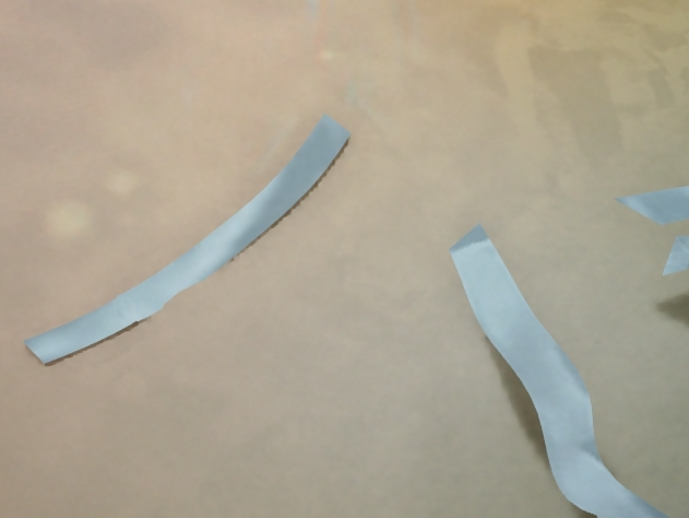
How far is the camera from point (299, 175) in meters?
0.580

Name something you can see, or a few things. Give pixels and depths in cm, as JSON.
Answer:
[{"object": "thin grey strip", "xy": [158, 286], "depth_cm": 55.7}]

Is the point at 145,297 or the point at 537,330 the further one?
the point at 145,297

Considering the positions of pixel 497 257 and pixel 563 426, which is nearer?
pixel 563 426

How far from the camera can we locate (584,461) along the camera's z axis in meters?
0.437

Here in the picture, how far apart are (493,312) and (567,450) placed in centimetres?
5.8

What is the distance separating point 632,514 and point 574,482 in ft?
0.045

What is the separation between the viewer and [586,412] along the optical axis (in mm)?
449

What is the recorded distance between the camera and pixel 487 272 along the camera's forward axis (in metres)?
0.506

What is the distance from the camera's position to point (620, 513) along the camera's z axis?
0.427 metres

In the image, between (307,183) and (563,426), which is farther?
(307,183)

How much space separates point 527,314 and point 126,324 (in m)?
0.116

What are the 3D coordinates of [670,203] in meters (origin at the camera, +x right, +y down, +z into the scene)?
(0.078, -0.013, 0.505)

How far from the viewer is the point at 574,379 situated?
0.459m

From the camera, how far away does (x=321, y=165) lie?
58.3 centimetres

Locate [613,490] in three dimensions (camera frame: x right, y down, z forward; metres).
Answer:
(0.055, 0.047, 0.432)

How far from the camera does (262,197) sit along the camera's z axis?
0.574m
